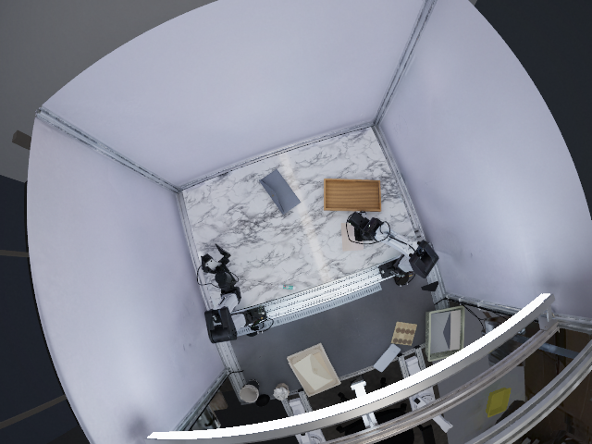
Question: The wooden tray located at (344, 190) — depth?
Answer: Approximately 4.3ft.

Question: Taking depth into account, what's the distance between the grey envelope located at (273, 185) and the wooden tray located at (344, 190)?
Answer: Approximately 1.2ft.

Question: Find the distance between point (327, 250) and the camera.
Answer: Approximately 4.2ft.

Question: i need the depth for the grey envelope located at (273, 185)
Answer: Approximately 4.4ft.

Question: Estimate the camera's range to point (313, 288).
Answer: Approximately 4.1ft.

Question: What depth would a depth sensor at the camera report for point (375, 152)?
Answer: Approximately 4.4ft.

Question: Depth of point (408, 277) from the viewer?
Answer: Approximately 4.1ft.

